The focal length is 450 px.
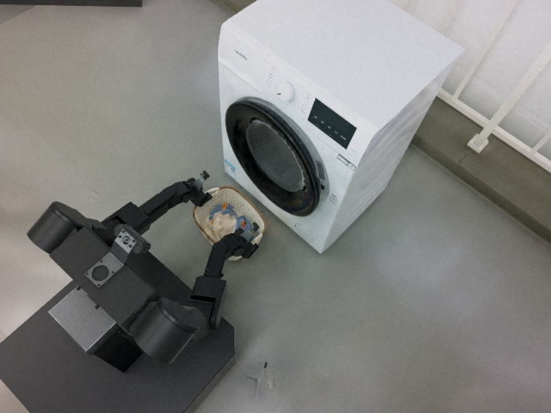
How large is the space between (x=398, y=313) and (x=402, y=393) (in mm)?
313

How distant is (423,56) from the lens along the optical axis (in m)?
1.37

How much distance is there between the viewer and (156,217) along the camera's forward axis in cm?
164.7

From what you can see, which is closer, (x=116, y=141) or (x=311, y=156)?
(x=311, y=156)

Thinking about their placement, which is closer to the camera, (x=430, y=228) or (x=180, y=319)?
(x=180, y=319)

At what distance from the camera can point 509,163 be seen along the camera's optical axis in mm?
2171

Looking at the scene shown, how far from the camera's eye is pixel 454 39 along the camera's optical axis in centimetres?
218.5

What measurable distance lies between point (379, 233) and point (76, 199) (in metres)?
1.38

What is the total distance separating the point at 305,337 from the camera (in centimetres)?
178.7

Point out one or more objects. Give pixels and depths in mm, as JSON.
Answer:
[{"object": "clothes", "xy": [222, 215], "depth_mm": 1893}, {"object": "washing machine", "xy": [323, 70], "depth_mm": 1315}]

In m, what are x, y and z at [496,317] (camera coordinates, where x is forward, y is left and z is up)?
(1.880, -0.935, -0.471)

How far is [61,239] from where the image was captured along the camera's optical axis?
3.709ft

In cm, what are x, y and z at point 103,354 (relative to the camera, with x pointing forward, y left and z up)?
(120.6, 46.6, -40.0)

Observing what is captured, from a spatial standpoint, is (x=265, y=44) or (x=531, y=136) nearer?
(x=265, y=44)

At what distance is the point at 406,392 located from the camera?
67.48 inches

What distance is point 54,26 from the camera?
8.244ft

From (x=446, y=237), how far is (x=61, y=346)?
5.362 feet

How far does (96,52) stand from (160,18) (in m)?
0.43
